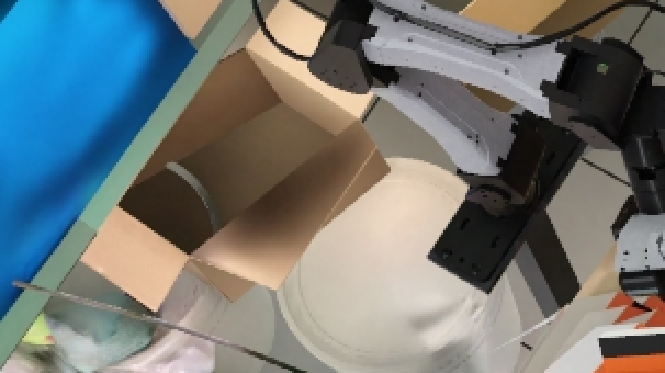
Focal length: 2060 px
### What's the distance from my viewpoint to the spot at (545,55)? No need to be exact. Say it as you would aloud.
one hundred eighty centimetres

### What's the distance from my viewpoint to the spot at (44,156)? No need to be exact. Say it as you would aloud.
two hundred fifty-four centimetres

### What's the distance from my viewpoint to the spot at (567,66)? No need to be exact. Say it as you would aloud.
one hundred eighty-one centimetres

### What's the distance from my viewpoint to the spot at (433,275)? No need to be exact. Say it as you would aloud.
two hundred eighty-four centimetres

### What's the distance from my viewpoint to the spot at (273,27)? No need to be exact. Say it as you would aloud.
two hundred eighty centimetres

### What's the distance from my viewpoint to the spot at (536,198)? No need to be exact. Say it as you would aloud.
two hundred twenty centimetres

